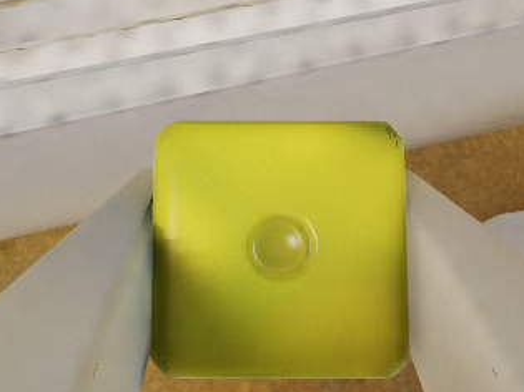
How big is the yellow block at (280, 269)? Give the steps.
Physical size ≈ 3.4 cm
Endpoints: (280, 121), (280, 378)
Size in pixels = 378 - 121 = 257 px
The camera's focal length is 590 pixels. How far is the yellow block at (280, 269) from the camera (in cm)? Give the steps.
Depth = focal length × physical size / size in pixels = 590 × 3.4 / 257 = 7.8 cm
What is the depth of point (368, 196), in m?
0.080
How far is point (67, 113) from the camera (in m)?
0.183
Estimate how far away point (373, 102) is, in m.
0.247
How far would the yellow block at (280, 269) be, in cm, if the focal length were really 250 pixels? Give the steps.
Depth = focal length × physical size / size in pixels = 250 × 3.4 / 257 = 3.3 cm
